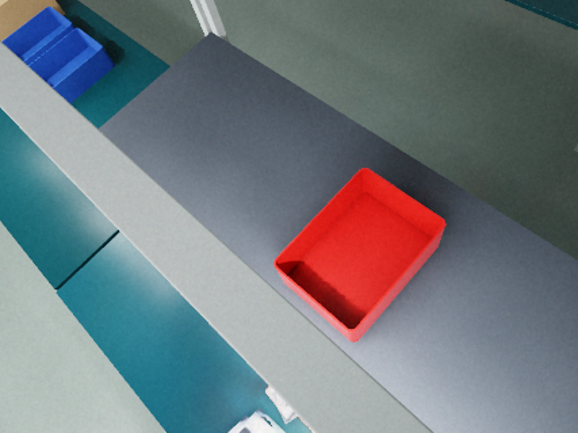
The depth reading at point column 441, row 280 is 967 millimeters.
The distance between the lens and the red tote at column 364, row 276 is 996 millimeters.
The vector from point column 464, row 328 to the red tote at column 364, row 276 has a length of 228 millimeters.
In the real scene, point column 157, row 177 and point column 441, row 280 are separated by 768 millimeters, point to point.
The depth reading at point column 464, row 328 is 918 millimeters.
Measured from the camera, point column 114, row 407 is 2139 millimeters away.
